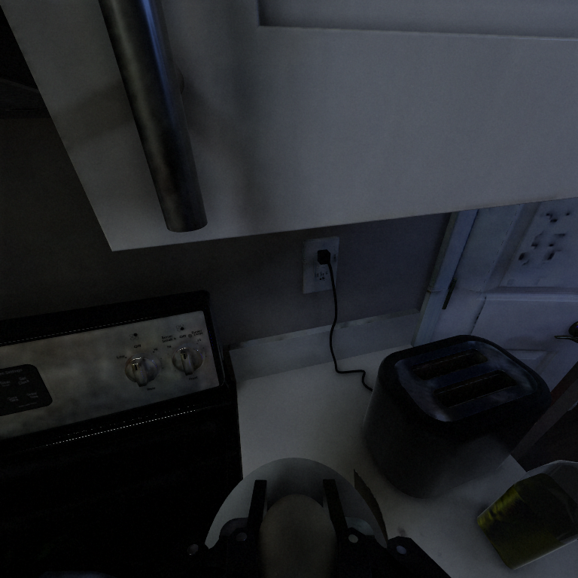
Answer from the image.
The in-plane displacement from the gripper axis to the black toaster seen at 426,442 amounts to 178mm right and 55mm down.
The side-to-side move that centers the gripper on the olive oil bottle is 284mm right.
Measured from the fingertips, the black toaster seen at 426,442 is 266mm away.
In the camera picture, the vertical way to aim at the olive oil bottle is down.
